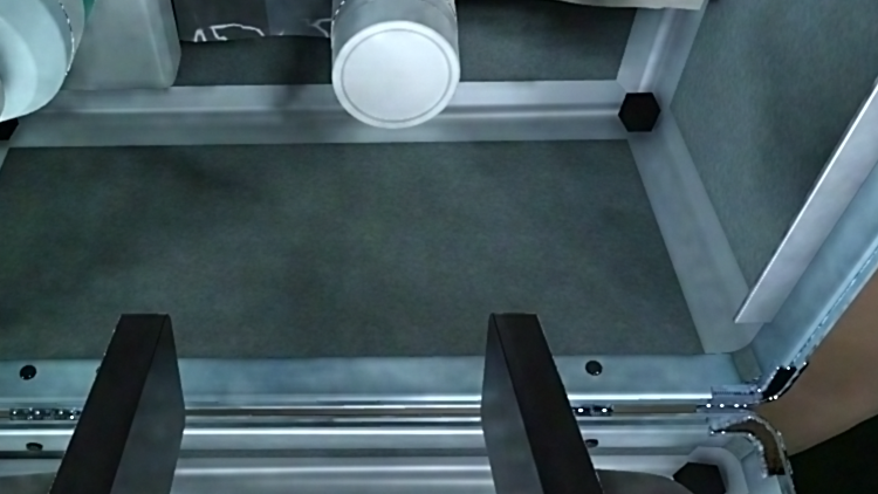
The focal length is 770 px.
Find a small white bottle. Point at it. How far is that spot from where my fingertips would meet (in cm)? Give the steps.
Where the fingertips would meet: at (329, 360), depth ≈ 11.9 cm
Small white bottle: at (383, 9), depth ≈ 18.7 cm
Forward = object depth − fingertip depth = 18.7 − 11.9 = 6.8 cm
Right of the fingertips ≈ 1.2 cm
Down from the fingertips ≈ -8.0 cm
Total distance = √(forward² + right² + down²) = √(6.8² + 1.2² + (-8.0)²) = 10.6 cm
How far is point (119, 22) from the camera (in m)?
0.227
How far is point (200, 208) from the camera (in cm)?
25.3
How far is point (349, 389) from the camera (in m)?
0.207
